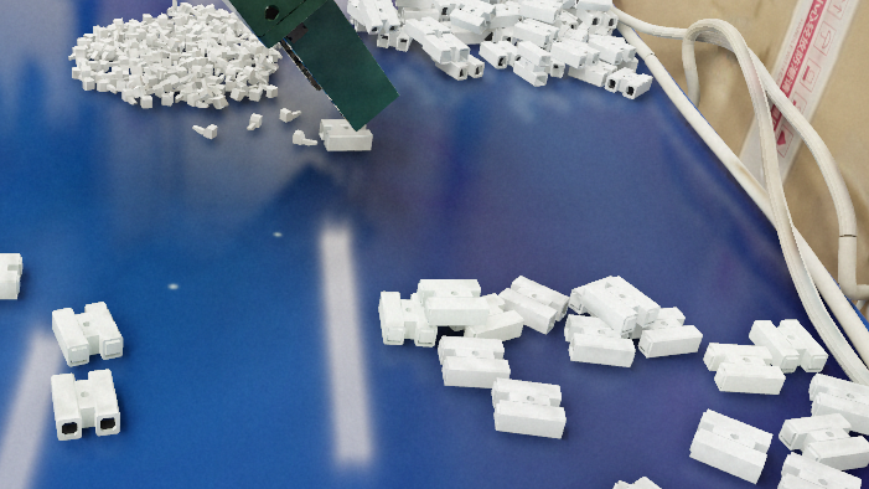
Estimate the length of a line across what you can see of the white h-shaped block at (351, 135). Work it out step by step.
True size ≈ 2.4 cm
Opposite edges: (319, 135), (371, 135)
Apparent size = 371 - 319 = 52 px
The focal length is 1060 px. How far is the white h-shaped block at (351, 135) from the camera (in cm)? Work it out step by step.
Distance = focal length · true size / apparent size = 1060 · 2.4 / 52 = 48.9 cm
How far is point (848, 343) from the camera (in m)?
0.388
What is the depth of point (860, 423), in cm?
34.0
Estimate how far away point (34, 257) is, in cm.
37.9
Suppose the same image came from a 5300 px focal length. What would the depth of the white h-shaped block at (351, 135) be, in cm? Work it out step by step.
Distance = focal length · true size / apparent size = 5300 · 2.4 / 52 = 244.6 cm
